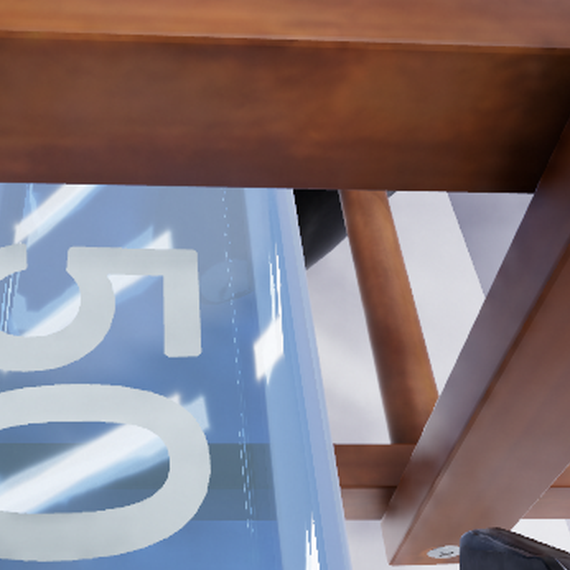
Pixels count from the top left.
Q1. between the spot at 503,247 and the spot at 358,303 which is further from camera
A1. the spot at 503,247

Q2. How far away from the viewer does the spot at 315,42 sit? I need it in cm.
A2. ~6.3 cm

Q3. Find the distance between the spot at 106,129 and the camera. I need it in cm.
A3. ~6.9 cm

Q4. Estimate the true distance between the spot at 315,42 and the spot at 417,188. I need it in cm.
A4. ~2.3 cm

Q5. I'm wondering how far the spot at 503,247 is from the spot at 358,303. I need it in cm.
A5. ~23.8 cm

Q6. What depth would a depth sensor at the camera report for the spot at 359,56? I need it in cm.
A6. ~6.5 cm

